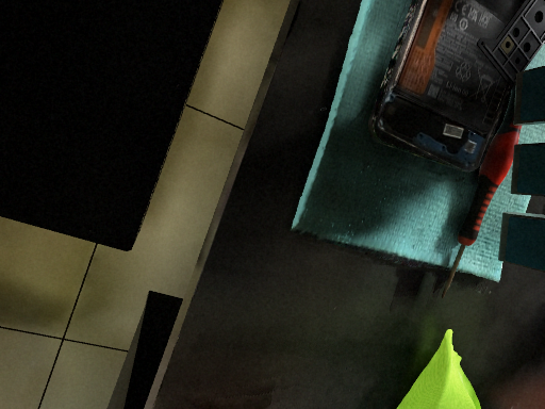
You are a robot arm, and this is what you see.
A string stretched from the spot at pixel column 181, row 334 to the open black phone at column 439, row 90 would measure 18.1 centimetres.
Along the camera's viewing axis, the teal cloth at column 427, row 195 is 19.0 centimetres out.
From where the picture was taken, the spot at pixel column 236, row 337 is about 18.1 centimetres away.
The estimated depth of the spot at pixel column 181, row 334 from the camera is 17.3 centimetres.
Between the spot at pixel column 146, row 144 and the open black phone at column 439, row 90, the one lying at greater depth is the spot at pixel column 146, row 144.
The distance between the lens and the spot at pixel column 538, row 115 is 15.1 centimetres.
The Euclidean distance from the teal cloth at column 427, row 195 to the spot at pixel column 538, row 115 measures 6.1 centimetres.
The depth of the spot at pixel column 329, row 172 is 17.2 centimetres.
